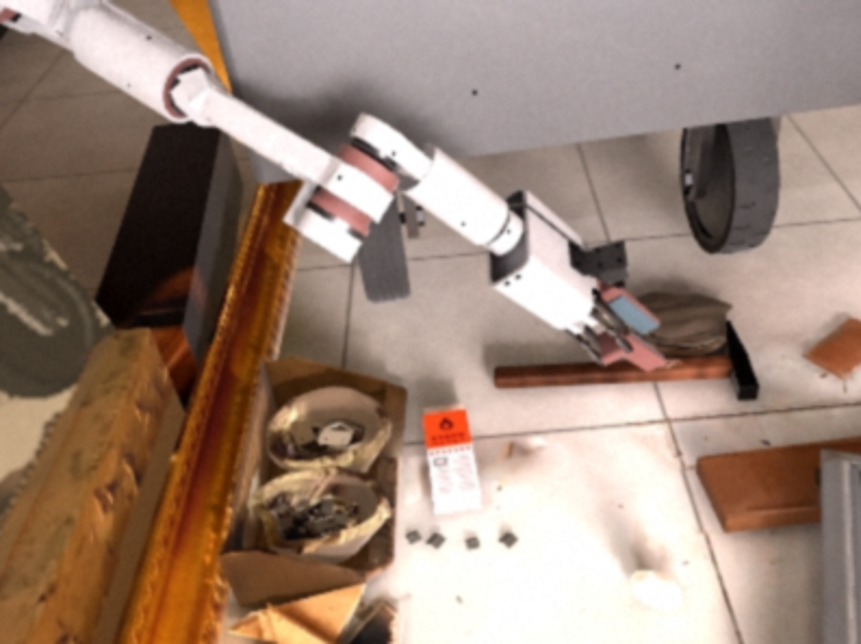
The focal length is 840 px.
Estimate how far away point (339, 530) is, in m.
0.658
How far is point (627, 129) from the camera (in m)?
0.731
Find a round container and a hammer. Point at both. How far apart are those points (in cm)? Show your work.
Round container: at (319, 408), depth ≈ 76.0 cm
Hammer: at (562, 376), depth ≈ 79.7 cm
Offset across the image ≈ 22.4 cm
Depth offset = 79.7 - 76.0 = 3.7 cm
Distance = √(offset across the image² + depth offset²) = √(22.4² + 3.7²) = 22.7 cm
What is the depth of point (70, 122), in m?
1.367
